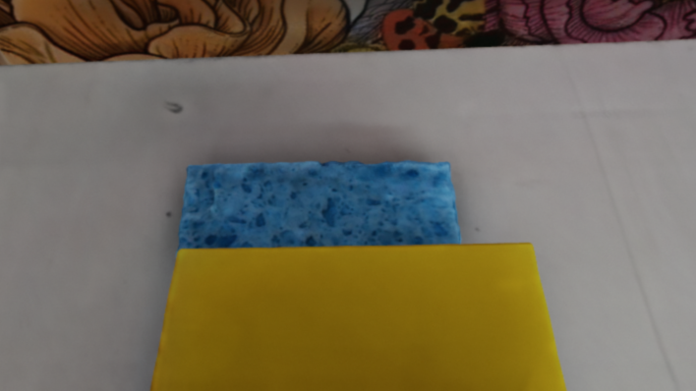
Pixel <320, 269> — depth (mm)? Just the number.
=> 102
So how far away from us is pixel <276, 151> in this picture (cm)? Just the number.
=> 17.9
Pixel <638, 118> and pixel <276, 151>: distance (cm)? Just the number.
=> 12.2
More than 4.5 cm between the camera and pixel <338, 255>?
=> Yes.
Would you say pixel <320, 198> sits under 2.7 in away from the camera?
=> No.
